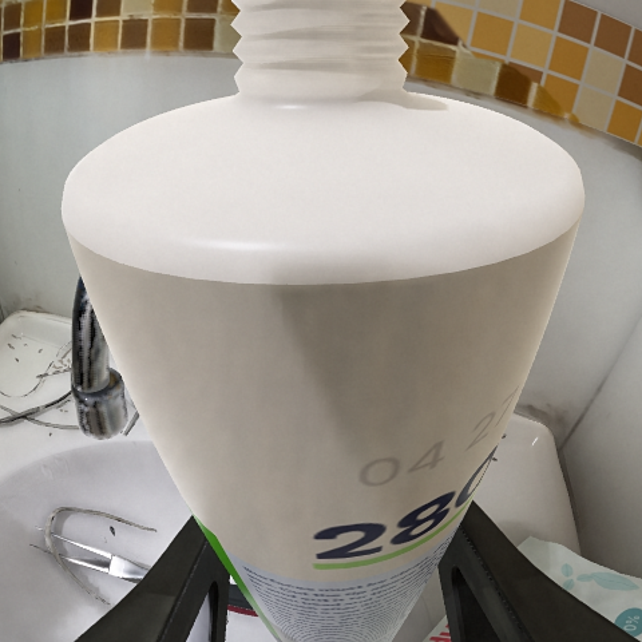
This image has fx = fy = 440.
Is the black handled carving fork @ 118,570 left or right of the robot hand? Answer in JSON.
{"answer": "left"}
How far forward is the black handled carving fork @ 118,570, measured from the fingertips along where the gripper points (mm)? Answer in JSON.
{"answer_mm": 94}
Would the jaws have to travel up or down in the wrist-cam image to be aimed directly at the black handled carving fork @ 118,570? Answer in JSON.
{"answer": "down"}
